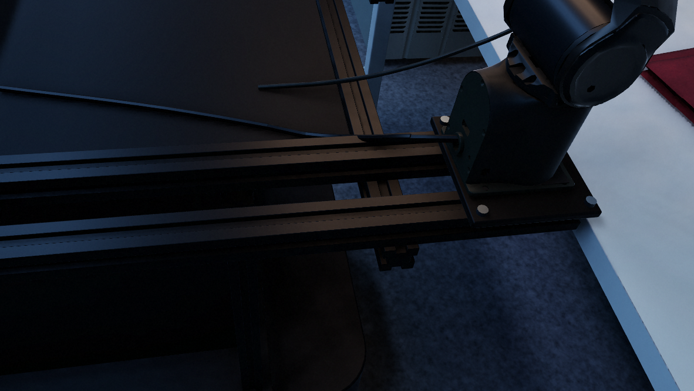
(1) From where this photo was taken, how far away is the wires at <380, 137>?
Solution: ~48.6 centimeters
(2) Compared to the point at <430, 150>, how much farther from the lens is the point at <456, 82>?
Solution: ~131.5 centimeters
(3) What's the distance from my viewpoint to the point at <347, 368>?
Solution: ~95.3 centimeters
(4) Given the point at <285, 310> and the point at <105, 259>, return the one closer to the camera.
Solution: the point at <105, 259>
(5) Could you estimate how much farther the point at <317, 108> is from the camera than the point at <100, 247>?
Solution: ~15.5 centimeters
